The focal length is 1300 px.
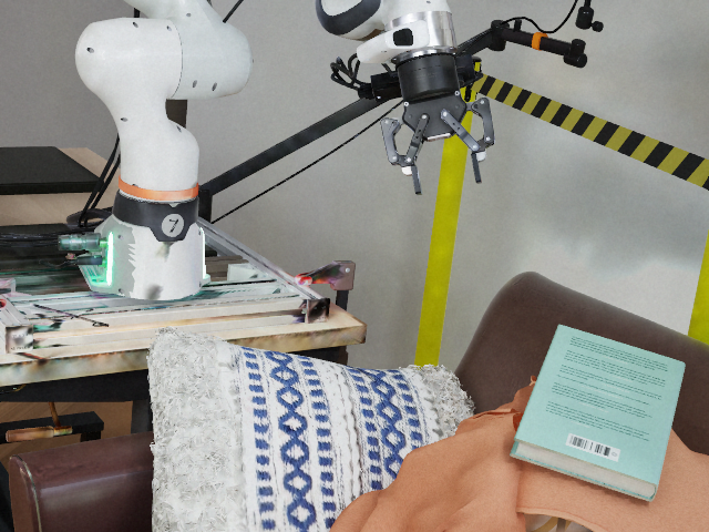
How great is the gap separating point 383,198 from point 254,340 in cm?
172.0

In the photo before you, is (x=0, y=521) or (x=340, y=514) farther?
(x=0, y=521)

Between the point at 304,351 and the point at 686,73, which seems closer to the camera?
the point at 304,351

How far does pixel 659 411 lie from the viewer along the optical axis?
146.8 centimetres

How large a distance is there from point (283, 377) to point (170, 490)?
0.23 m

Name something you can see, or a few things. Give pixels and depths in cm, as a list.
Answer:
- barrier post (459, 150): 317.0 cm
- teal book (628, 419): 144.8 cm

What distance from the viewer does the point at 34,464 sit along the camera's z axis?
1.60 m

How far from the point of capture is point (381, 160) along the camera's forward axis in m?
3.55

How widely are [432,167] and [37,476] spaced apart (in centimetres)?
209.4

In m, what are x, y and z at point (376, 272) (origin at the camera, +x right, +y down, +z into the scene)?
(0.061, 0.017, 3.644)

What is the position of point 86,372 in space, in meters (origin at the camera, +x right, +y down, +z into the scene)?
(-0.365, 0.146, 1.769)

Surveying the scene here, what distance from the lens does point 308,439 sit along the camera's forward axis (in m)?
1.64

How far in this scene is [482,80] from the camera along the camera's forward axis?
3.05m

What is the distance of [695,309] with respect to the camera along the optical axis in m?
2.10

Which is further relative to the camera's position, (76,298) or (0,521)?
(0,521)

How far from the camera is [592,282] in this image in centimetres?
348.6

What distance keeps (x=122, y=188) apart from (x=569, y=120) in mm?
1102

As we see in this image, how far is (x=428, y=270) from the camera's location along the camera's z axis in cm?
328.1
